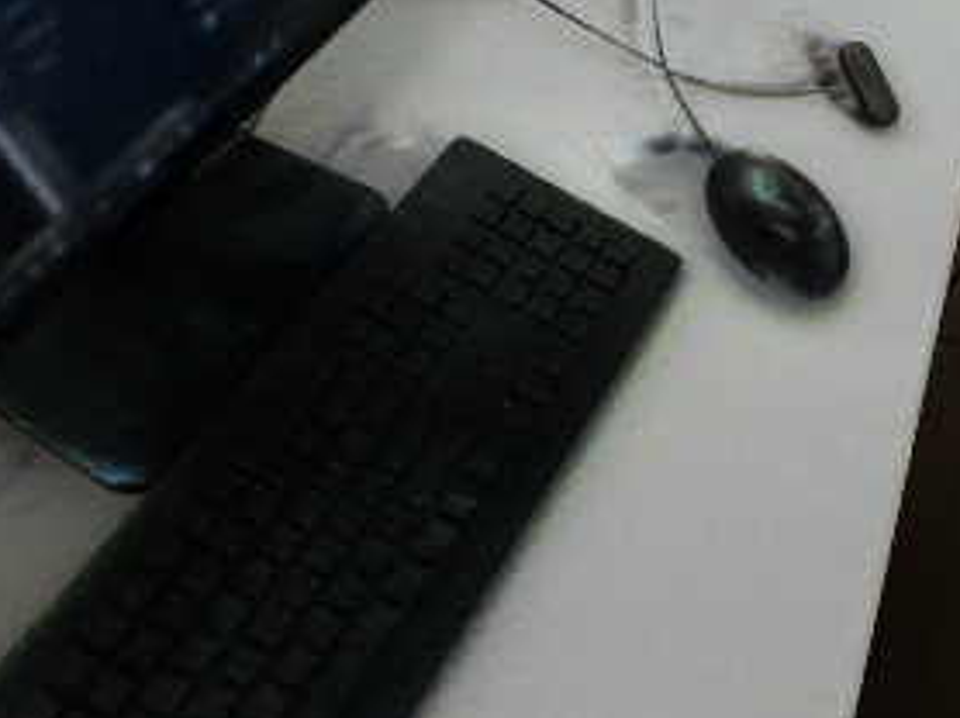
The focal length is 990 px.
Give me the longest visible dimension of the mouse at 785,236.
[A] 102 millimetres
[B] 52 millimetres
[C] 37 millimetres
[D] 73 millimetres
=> A
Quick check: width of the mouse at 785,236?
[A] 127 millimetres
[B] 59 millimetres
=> B
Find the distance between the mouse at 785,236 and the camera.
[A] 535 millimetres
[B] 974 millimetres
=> A
